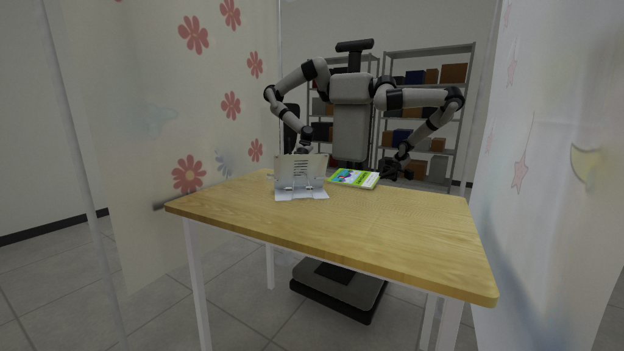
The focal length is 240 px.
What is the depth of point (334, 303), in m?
1.254
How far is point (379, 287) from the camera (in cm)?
127.4
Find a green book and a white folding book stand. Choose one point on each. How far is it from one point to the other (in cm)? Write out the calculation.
Green book: at (368, 180), depth ≈ 107.0 cm
White folding book stand: at (284, 164), depth ≈ 91.2 cm
Offset across the image ≈ 35.6 cm
Depth offset = 107.0 − 91.2 = 15.8 cm
Straight-line distance = √(offset across the image² + depth offset²) = √(35.6² + 15.8²) = 38.9 cm
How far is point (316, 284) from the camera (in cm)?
129.6
